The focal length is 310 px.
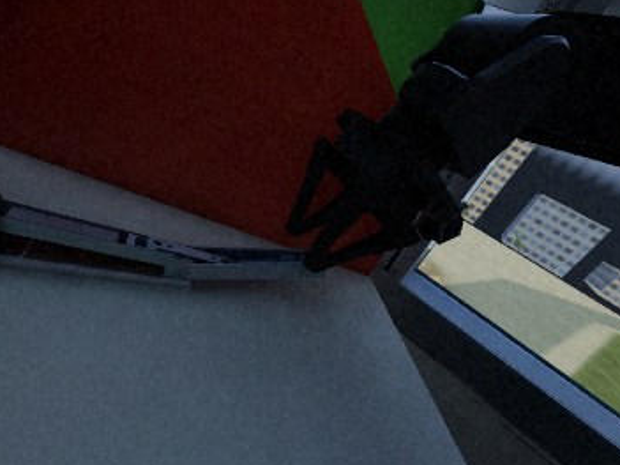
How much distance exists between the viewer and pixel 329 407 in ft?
0.60

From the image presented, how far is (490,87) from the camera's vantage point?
6.94 inches

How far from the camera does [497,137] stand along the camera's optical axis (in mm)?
198

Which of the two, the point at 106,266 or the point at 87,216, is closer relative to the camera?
the point at 106,266

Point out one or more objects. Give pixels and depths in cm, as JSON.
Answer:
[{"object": "stapler", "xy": [158, 260], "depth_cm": 19.7}]

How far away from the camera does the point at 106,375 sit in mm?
141

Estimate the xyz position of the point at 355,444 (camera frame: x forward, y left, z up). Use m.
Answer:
(0.170, -0.026, -0.121)

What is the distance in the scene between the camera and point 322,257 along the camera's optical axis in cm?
21.7

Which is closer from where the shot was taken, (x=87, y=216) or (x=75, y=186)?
(x=87, y=216)

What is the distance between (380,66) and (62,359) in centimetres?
28.9

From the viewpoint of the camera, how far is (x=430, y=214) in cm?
27.3

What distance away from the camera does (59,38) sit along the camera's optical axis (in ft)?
0.75

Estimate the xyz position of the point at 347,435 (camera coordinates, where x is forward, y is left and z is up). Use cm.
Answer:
(17.2, -2.1, -11.7)

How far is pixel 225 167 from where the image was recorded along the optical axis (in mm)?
286

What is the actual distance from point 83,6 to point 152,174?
12.2cm

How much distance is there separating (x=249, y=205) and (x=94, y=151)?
13.8 cm

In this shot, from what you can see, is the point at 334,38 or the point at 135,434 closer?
the point at 135,434

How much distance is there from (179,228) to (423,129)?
0.686ft
